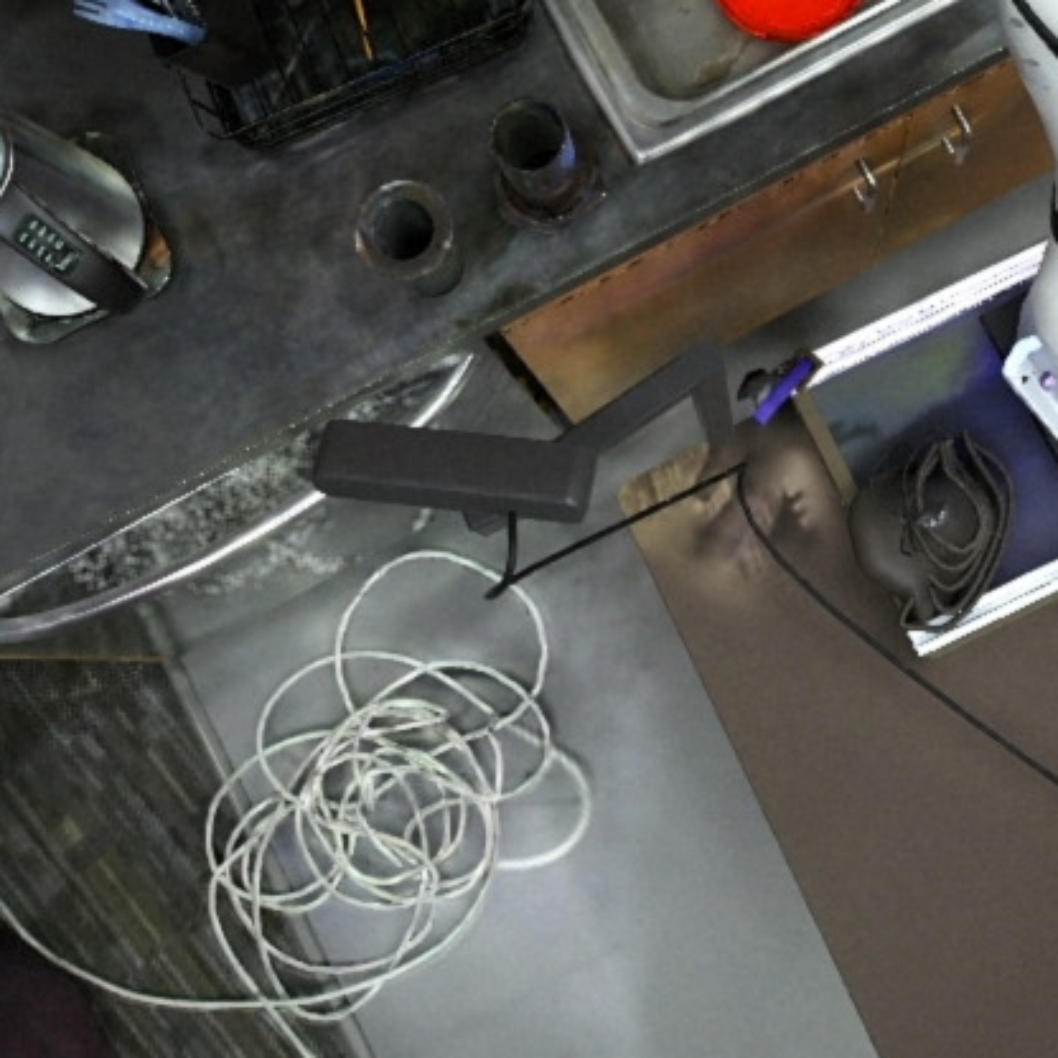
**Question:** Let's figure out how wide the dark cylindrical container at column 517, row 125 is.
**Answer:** About 0.10 m.

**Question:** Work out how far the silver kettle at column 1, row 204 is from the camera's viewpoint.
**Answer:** About 1.22 m.

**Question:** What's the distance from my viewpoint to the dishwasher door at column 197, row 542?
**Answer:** About 1.63 m.

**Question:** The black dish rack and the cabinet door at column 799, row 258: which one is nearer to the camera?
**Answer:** The black dish rack.

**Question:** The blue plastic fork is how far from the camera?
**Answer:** About 1.30 m.

